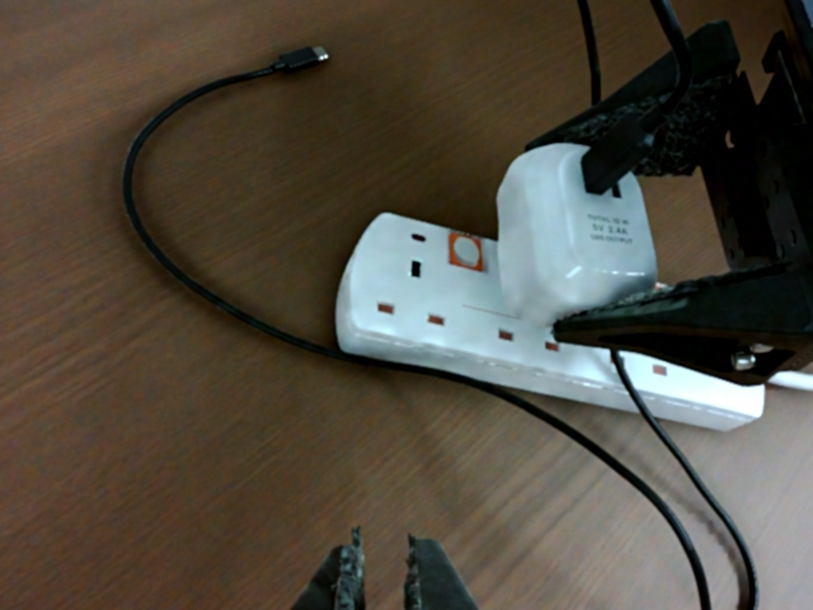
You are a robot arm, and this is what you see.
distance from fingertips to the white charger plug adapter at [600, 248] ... 0.149m.
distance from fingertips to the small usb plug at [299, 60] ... 0.305m.
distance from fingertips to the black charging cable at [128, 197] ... 0.223m.
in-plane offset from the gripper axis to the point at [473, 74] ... Right: 0.051m; up: 0.058m.
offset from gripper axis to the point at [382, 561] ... Left: 0.003m; down: 0.112m.
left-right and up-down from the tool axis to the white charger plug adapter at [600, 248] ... Right: 0.071m; up: 0.011m.
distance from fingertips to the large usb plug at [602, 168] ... 0.159m.
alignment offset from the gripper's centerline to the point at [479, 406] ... Right: 0.040m; down: 0.078m.
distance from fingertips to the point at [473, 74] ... 0.345m.
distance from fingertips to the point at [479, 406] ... 0.199m.
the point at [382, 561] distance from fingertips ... 0.165m.
